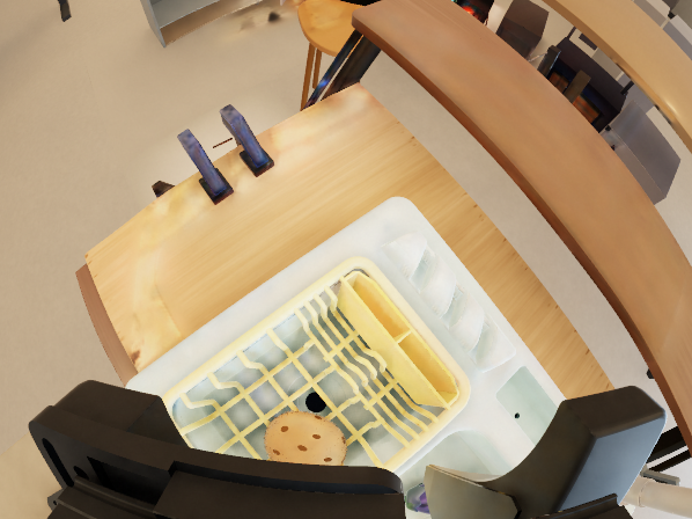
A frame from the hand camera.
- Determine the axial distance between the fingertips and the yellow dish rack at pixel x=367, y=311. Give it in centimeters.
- About 10.1 cm
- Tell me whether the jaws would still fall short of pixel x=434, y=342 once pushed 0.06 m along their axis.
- Yes
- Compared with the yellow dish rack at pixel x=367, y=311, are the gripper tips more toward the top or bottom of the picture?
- Bottom
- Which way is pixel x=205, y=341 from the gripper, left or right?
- Left
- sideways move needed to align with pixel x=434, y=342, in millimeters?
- 49 mm to the right
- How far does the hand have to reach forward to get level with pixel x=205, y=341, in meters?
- About 0.083 m
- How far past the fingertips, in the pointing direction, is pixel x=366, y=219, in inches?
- About 5.6 in
